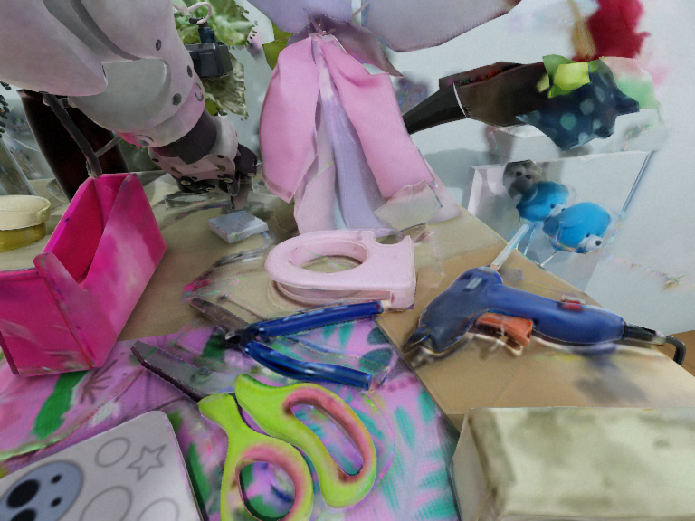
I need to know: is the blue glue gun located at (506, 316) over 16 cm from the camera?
yep
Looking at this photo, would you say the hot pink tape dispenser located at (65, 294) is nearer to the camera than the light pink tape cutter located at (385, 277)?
yep
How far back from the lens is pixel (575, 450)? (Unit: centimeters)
13.6
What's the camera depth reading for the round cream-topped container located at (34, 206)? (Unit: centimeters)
39.8
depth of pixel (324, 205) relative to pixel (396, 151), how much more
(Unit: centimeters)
5.4
